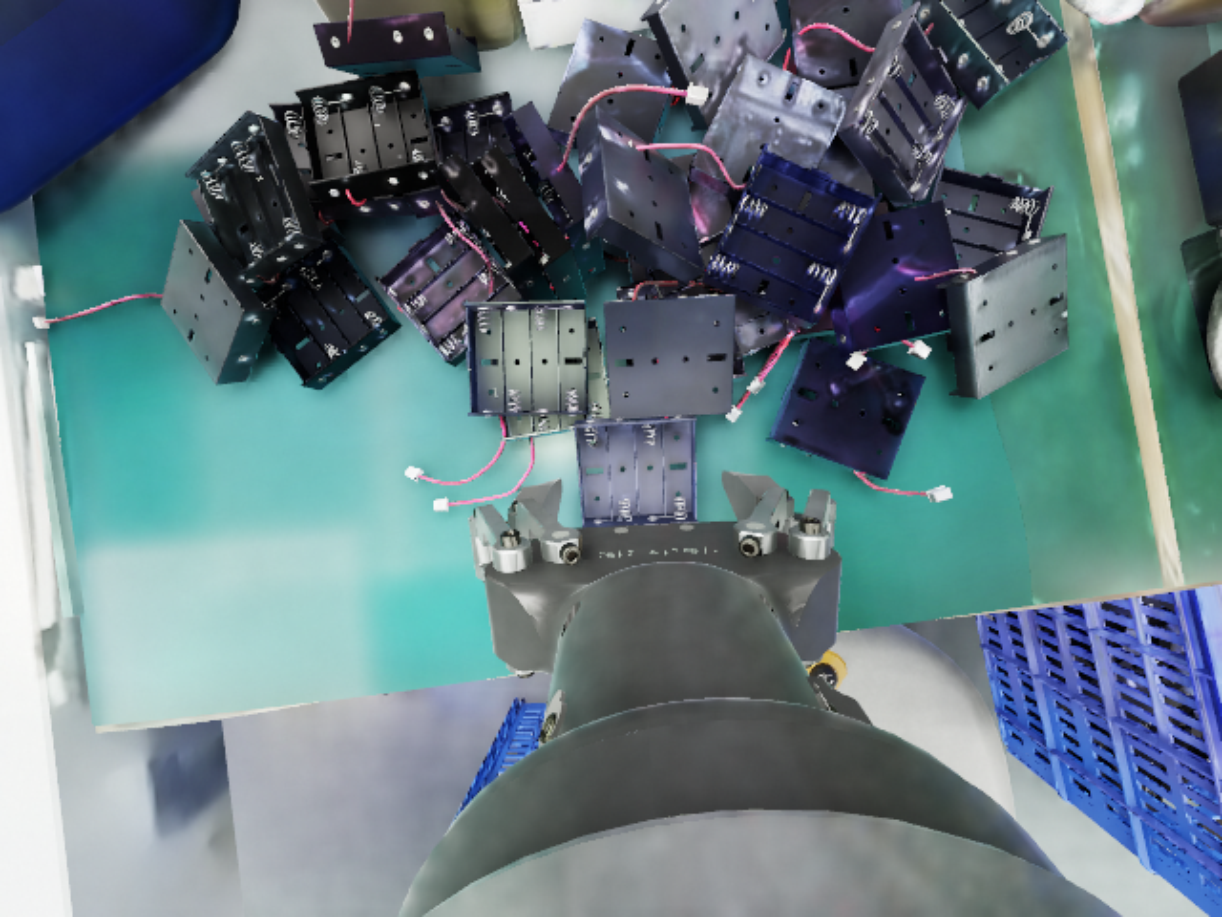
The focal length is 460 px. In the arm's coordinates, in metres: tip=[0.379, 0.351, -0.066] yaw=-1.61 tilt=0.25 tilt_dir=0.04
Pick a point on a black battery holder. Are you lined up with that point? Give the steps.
Black battery holder: pixel (638, 493)
Where the gripper would land: (640, 476)
Error right in the picture ≈ -0.002 m
Error up in the picture ≈ -0.009 m
Picture right, in the arm's axes = (cos(yaw), sin(yaw)) = (cos(-1.61), sin(-1.61)) = (-0.039, -0.999)
Picture up, in the arm's axes = (-sin(yaw), cos(yaw)) = (0.999, -0.039)
Move = error right × picture right + error up × picture up = -0.002 × (-0.039, -0.999) + (-0.009) × (0.999, -0.039) = (-0.009, 0.002) m
New position = tip + move = (0.379, 0.351) + (-0.009, 0.002) = (0.370, 0.353) m
Distance to move = √((-0.009)² + 0.002²) = 0.009 m
Lined up (within 0.02 m)? 0.009 < 0.02, so yes
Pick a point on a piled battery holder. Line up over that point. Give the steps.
Piled battery holder: pixel (346, 335)
Where the gripper would land: (640, 476)
Error right in the picture ≈ -0.169 m
Error up in the picture ≈ 0.091 m
Picture right, in the arm's axes = (cos(yaw), sin(yaw)) = (cos(-1.61), sin(-1.61)) = (-0.039, -0.999)
Picture up, in the arm's axes = (-sin(yaw), cos(yaw)) = (0.999, -0.039)
Move = error right × picture right + error up × picture up = -0.169 × (-0.039, -0.999) + 0.091 × (0.999, -0.039) = (0.098, 0.165) m
New position = tip + move = (0.379, 0.351) + (0.098, 0.165) = (0.477, 0.516) m
Distance to move = √(0.098² + 0.165²) = 0.192 m
Already lined up (within 0.02 m)? 0.192 ≥ 0.02, so no
